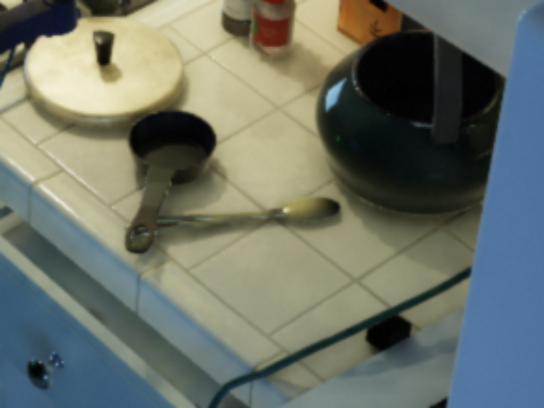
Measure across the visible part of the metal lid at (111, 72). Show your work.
Real size ≈ 16.2 cm
Endpoints: (22, 72), (184, 72)
Size in pixels = 184 − 22 = 162 px
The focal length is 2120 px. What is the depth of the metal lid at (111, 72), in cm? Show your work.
Distance = focal length × real size / size in pixels = 2120 × 16.2 / 162 = 212.0 cm
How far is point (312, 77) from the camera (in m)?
2.171
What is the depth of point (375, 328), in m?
1.878
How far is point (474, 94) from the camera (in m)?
2.132
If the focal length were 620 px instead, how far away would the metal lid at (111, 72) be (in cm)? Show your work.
Distance = focal length × real size / size in pixels = 620 × 16.2 / 162 = 62.0 cm
